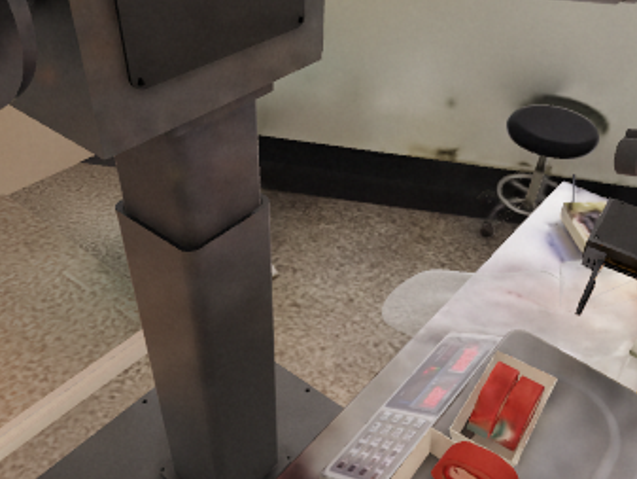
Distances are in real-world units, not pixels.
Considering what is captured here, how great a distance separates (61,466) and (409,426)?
0.788 meters

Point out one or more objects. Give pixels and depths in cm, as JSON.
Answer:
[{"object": "red slab", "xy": [520, 417], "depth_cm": 70.8}, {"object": "black stool", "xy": [535, 135], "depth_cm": 221.0}]

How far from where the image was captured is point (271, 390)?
3.651 ft

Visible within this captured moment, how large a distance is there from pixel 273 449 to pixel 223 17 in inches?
33.04

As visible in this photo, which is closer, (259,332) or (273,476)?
(259,332)

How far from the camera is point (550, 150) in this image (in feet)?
7.124

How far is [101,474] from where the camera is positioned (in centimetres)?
126.1

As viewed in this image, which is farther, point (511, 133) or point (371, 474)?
point (511, 133)

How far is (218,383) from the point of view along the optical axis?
966mm

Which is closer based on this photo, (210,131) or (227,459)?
(210,131)

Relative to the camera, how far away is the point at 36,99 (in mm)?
651

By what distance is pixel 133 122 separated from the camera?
24.76 inches

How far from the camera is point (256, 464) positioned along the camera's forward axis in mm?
1192

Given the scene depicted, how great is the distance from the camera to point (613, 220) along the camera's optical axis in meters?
0.850

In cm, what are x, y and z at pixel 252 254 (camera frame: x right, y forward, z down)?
(-9.0, 89.3, 2.1)

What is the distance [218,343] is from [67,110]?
411 mm

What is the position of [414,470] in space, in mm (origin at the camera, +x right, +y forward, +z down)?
(109, 720, 261)

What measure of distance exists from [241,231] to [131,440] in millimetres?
682
